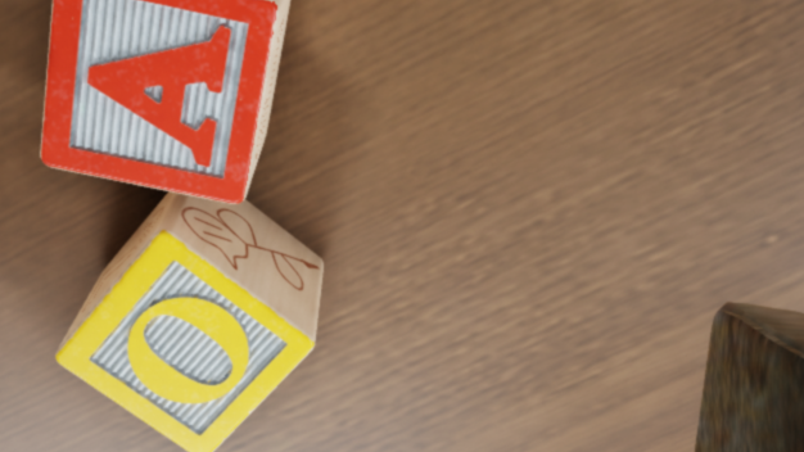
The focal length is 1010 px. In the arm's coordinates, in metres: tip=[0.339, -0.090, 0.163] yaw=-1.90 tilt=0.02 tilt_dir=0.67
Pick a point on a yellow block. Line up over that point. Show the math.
Yellow block: pixel (216, 319)
Where the gripper would land: (339, 76)
Error right in the picture ≈ -0.017 m
Error up in the picture ≈ -0.030 m
Picture right, in the arm's axes = (cos(yaw), sin(yaw)) = (cos(-1.90), sin(-1.90)) = (-0.323, -0.946)
Picture up, in the arm's axes = (-sin(yaw), cos(yaw)) = (0.946, -0.323)
Move = error right × picture right + error up × picture up = -0.017 × (-0.323, -0.946) + (-0.030) × (0.946, -0.323) = (-0.023, 0.026) m
New position = tip + move = (0.339, -0.090) + (-0.023, 0.026) = (0.316, -0.064) m
Length of the move = √((-0.023)² + 0.026²) = 0.035 m
Lined up before moving (within 0.02 m)? 0.035 ≥ 0.02, so no
